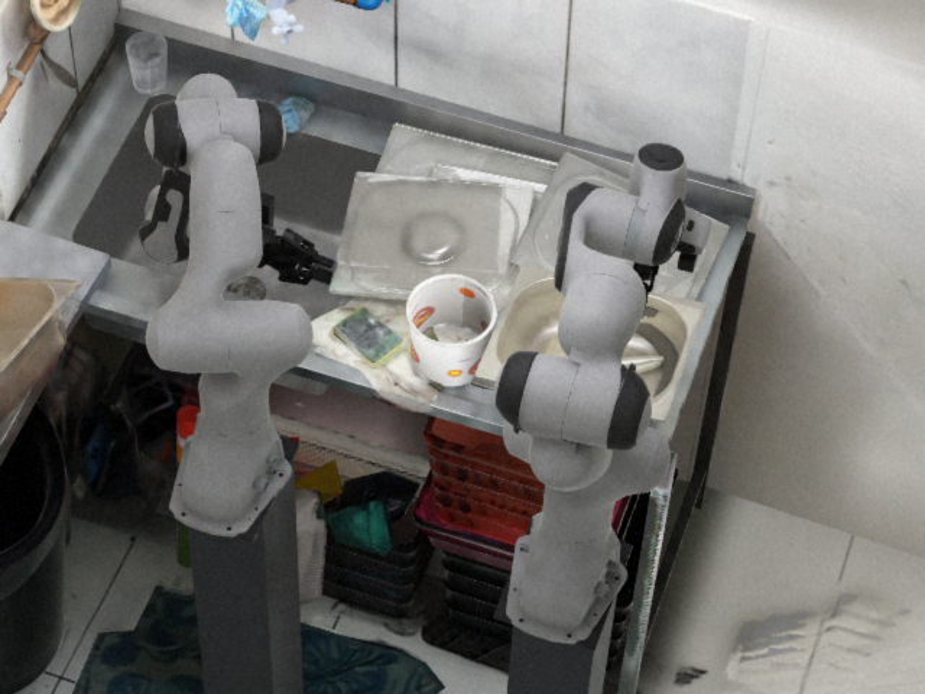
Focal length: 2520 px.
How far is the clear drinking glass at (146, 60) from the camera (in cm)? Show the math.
Real size ≈ 11.6 cm
Opposite edges: (146, 30), (146, 93)
Size in pixels = 93 − 30 = 63 px
Depth = focal length × real size ÷ size in pixels = 2520 × 11.6 ÷ 63 = 464.0 cm
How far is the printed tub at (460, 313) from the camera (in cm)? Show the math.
Real size ≈ 18.8 cm
Opposite edges: (451, 274), (451, 386)
Size in pixels = 386 − 274 = 112 px
Depth = focal length × real size ÷ size in pixels = 2520 × 18.8 ÷ 112 = 423.0 cm
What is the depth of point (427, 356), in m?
4.23
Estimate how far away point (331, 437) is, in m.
5.14
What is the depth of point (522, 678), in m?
4.29
